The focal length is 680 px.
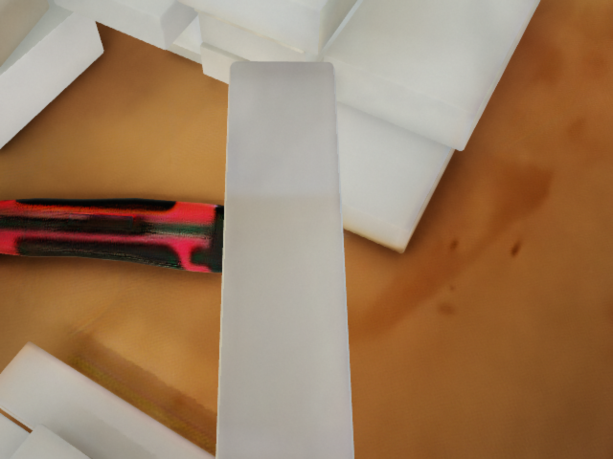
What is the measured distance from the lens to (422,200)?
37.6 centimetres

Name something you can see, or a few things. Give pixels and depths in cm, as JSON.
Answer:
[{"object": "white foam bar", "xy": [283, 132], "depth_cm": 17.8}]

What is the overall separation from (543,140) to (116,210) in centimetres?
26.8

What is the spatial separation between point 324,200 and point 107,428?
0.192 meters

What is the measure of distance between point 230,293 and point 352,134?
0.835 ft

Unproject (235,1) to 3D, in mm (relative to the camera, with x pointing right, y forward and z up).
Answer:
(-35, 330, 111)

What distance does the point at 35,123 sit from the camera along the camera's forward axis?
0.429 metres

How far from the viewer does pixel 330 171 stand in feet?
0.570

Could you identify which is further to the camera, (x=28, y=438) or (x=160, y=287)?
(x=160, y=287)

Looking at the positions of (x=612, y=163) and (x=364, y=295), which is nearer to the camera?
(x=364, y=295)

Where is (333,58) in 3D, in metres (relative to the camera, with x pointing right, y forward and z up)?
(0.015, 0.385, 0.097)

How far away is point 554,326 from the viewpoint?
1.205 ft

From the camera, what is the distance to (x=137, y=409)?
0.312 m

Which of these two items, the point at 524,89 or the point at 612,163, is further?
the point at 524,89

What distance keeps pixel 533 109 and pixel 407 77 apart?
0.117m

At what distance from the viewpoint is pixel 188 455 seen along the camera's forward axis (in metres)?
0.301

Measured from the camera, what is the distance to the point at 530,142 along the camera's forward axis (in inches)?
17.07

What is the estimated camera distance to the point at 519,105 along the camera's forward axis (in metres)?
0.450
